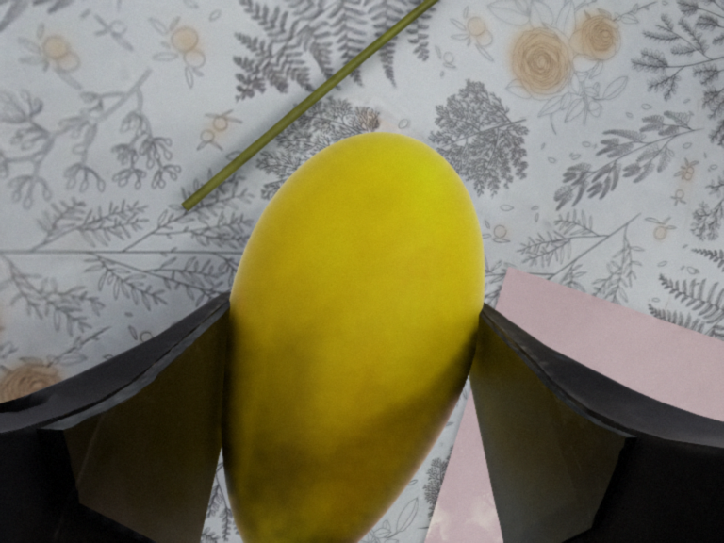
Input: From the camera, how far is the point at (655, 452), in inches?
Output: 2.4
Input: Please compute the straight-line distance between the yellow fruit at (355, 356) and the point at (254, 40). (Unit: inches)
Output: 8.1
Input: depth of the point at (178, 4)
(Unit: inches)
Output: 9.7
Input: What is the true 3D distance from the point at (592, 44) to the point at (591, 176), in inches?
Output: 3.0
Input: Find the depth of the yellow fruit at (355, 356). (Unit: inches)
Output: 4.3
